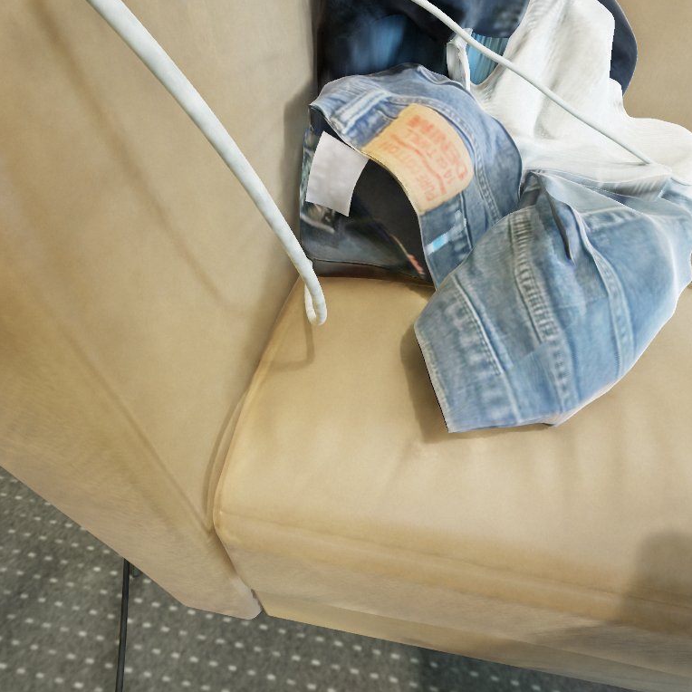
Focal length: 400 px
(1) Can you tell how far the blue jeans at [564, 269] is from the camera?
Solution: 24.2 centimeters
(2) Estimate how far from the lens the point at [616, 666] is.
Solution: 40.2 centimeters
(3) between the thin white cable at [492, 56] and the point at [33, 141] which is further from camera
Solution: the thin white cable at [492, 56]
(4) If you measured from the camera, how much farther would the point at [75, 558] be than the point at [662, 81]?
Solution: 16.9 centimeters
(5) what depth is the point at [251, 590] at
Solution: 44.0 centimeters
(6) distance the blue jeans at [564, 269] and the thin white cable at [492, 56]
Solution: 16.8 centimeters
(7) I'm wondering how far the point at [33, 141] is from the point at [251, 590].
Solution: 46.7 centimeters
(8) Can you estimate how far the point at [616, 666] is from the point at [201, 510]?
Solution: 45.0 centimeters
